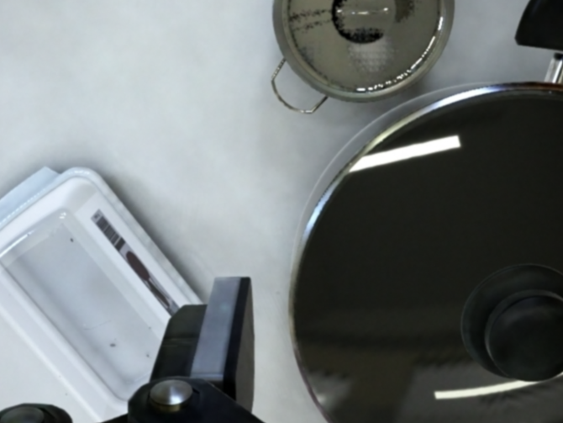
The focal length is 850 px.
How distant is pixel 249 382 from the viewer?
138 millimetres

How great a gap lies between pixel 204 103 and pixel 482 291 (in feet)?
0.716

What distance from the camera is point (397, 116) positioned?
1.585 ft

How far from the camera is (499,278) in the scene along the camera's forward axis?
43.9 centimetres

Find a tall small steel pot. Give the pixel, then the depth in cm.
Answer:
[449, 23], 47.3 cm

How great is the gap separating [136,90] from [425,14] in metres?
0.189

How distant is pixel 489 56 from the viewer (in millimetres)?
544

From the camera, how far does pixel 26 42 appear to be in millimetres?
539

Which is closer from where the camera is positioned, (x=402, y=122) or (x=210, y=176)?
(x=402, y=122)

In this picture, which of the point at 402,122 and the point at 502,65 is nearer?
the point at 402,122

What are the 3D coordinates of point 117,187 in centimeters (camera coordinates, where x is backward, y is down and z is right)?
(-56.3, -1.6, -10.9)

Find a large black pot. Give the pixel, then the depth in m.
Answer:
(551, 4), 0.432 m

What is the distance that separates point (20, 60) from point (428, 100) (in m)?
0.257

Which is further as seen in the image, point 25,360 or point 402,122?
point 25,360

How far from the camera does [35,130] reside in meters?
0.553

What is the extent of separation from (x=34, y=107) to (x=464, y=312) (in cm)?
30.0

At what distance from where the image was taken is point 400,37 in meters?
0.476

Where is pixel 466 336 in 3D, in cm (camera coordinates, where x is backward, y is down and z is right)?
(-44.8, 6.6, 9.8)

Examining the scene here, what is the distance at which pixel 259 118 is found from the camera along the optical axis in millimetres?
553

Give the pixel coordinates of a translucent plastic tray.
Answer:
(11, 210)
